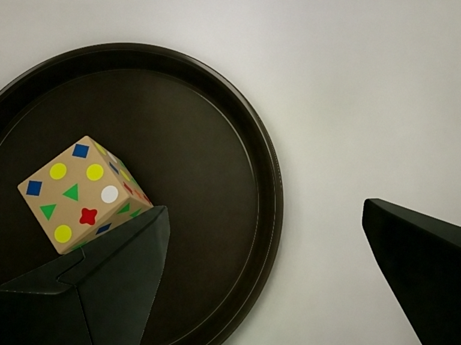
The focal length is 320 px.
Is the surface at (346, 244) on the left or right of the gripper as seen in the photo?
right

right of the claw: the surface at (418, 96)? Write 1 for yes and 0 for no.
1

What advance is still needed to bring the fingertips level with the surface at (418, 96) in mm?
184

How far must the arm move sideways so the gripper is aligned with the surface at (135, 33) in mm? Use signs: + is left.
104

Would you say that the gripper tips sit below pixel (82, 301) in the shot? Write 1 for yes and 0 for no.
0

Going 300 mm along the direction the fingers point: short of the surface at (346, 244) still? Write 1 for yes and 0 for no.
0

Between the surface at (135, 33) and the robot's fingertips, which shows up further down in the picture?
the robot's fingertips

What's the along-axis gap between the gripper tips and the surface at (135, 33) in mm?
226

